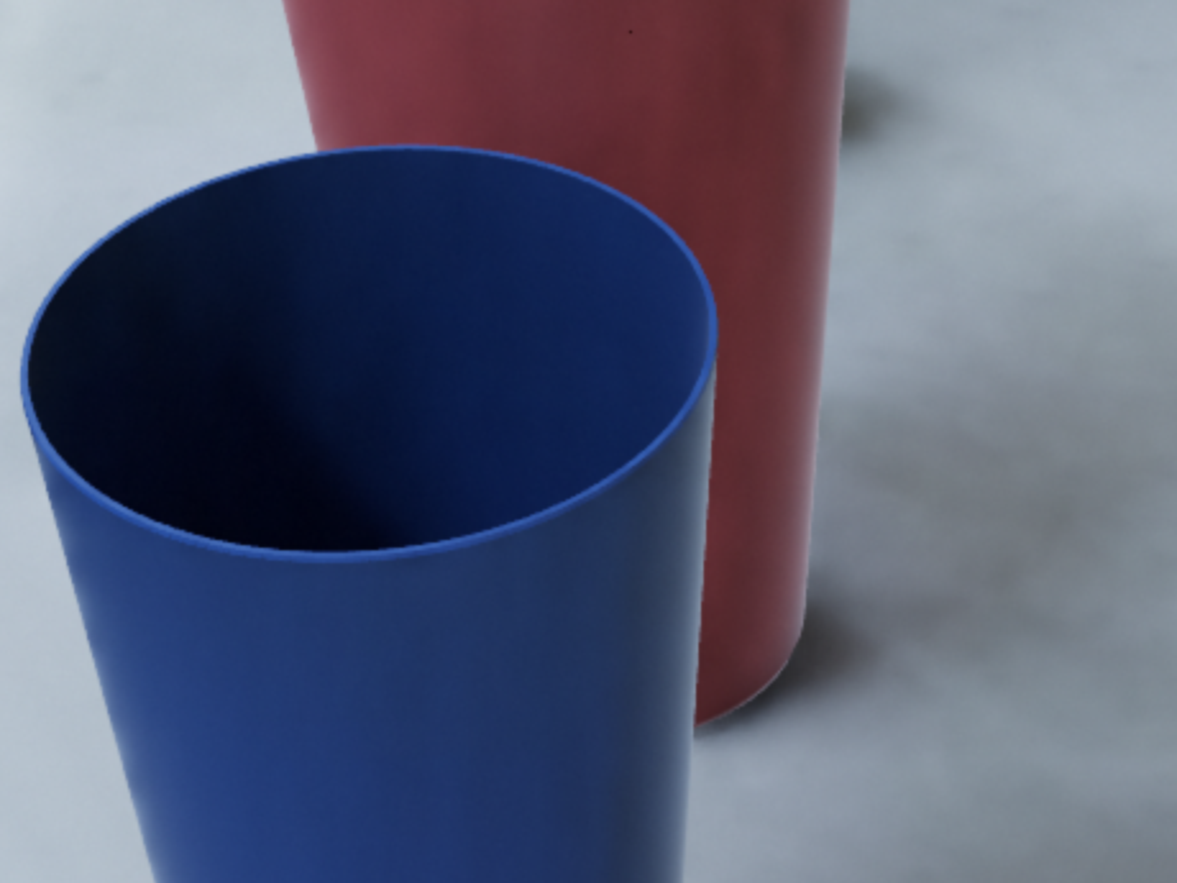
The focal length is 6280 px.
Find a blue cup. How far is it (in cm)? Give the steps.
Pixel: (433, 454)
Opposite edges: (110, 725), (690, 762)
Size in the image = sqrt((690 - 110)**2 + (762 - 725)**2) = 581 px
Physical size ~ 7.7 cm
Distance from the camera = focal length * physical size / size in the image = 6280 * 7.7 / 581 = 83.2 cm
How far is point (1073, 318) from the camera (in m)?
1.067
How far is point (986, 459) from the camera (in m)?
1.037
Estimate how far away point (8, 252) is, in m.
1.110
